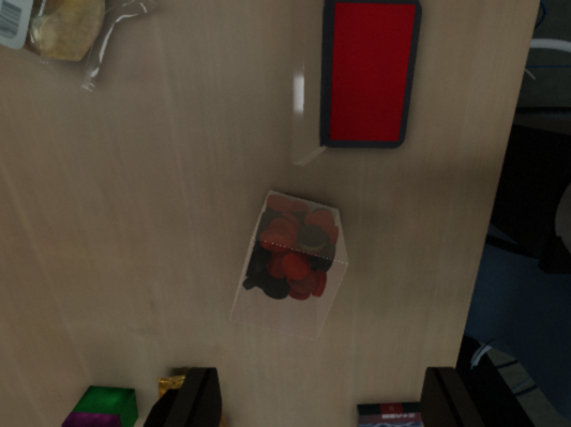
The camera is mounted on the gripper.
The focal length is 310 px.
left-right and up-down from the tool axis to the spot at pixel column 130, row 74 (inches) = left by 6.7; up by 3.8
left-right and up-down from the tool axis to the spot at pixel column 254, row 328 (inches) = left by 3.1; down by 8.1
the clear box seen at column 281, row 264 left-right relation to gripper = left
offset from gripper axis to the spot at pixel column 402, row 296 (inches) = right by 4.3; down by 6.2
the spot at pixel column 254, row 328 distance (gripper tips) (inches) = 13.1
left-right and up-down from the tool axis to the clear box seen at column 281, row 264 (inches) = left by 1.1; down by 1.7
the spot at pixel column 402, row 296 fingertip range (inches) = 12.5
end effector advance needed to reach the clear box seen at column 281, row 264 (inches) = 5.5
